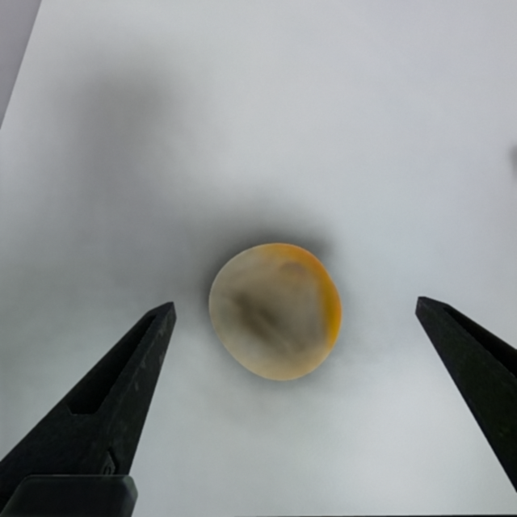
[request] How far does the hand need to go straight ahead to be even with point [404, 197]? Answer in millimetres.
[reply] about 79 mm
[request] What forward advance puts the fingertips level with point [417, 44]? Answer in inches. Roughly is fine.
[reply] about 5 in
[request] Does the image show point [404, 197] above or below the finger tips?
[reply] above
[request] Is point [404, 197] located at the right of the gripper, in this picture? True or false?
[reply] true
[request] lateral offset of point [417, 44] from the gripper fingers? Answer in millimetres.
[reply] 79 mm to the right
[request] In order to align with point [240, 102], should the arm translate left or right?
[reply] left
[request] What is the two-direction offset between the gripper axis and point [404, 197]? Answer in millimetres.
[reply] 69 mm to the right, 21 mm up
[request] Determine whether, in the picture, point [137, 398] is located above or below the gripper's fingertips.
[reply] below
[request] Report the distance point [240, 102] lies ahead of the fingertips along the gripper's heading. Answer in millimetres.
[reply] about 110 mm
